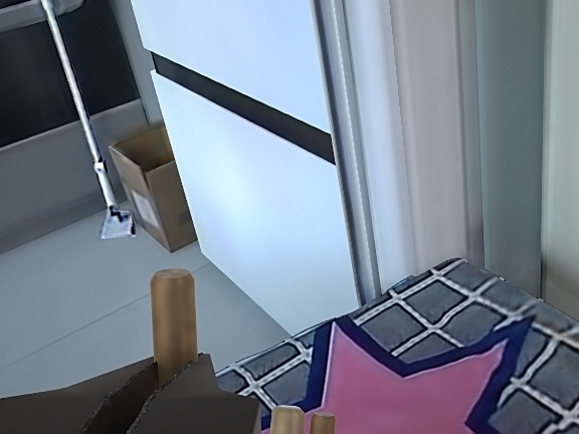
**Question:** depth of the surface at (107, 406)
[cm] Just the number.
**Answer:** 7.8

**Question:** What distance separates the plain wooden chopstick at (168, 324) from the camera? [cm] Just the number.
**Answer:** 10.0

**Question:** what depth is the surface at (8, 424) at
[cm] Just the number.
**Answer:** 7.3

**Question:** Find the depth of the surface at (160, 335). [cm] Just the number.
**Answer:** 10.0

